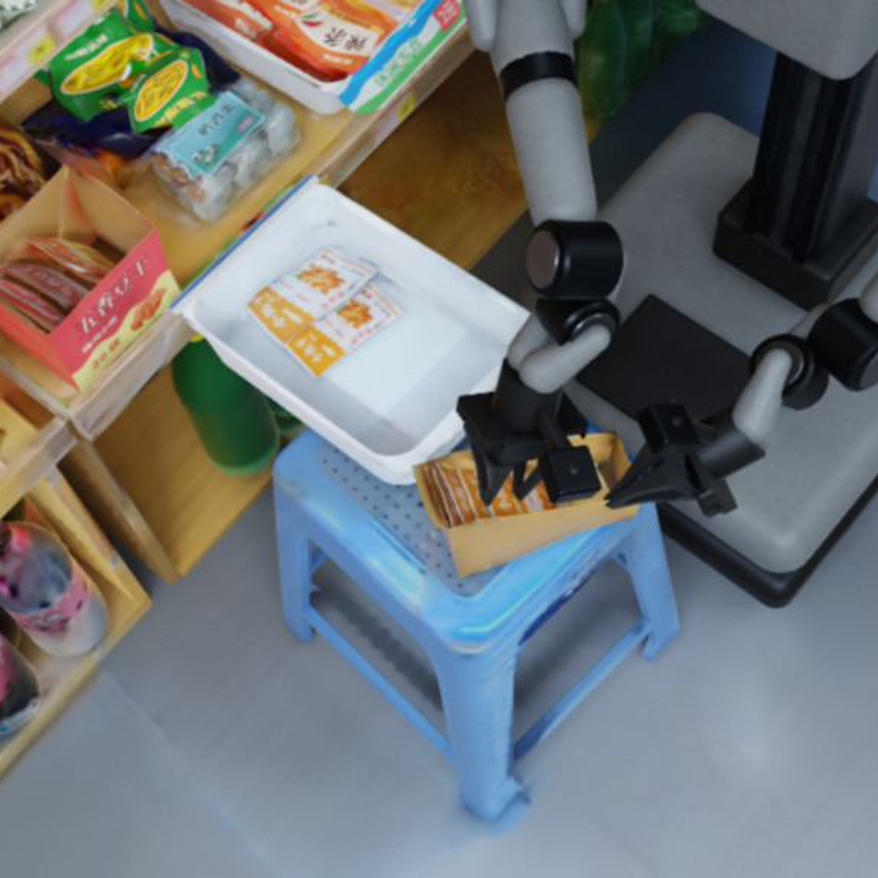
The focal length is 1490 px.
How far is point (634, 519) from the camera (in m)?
1.466
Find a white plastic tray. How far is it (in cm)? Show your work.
Location: (381, 390)
Opposite edges: (287, 409), (413, 239)
Size in the image = sqrt((413 - 287)**2 + (409 - 239)**2) = 212 px
Actual size ~ 21.9 cm
Depth = focal length * actual size / size in the image = 1490 * 21.9 / 212 = 153.9 cm
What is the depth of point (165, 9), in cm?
172.3
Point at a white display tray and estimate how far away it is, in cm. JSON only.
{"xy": [386, 63], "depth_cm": 160.2}
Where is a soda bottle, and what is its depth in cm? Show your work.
Location: (51, 575)
Opposite edges: (12, 615), (72, 558)
Size in the image = sqrt((72 - 12)**2 + (615 - 558)**2) = 83 px
Actual size ~ 9.6 cm
Depth = focal length * actual size / size in the image = 1490 * 9.6 / 83 = 172.3 cm
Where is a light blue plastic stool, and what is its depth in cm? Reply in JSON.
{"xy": [467, 657], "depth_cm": 140.7}
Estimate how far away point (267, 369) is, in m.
1.566
